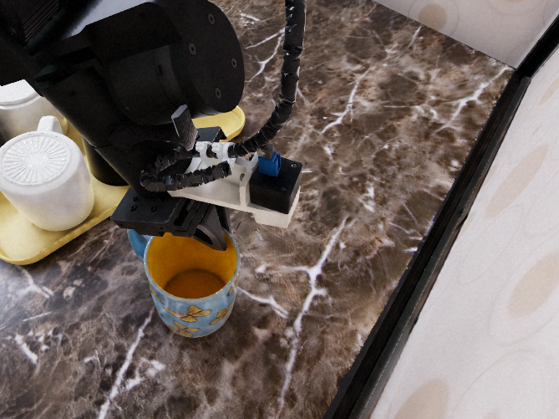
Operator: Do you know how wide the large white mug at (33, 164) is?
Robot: 0.091 m
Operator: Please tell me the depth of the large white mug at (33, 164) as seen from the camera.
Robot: 0.435 m
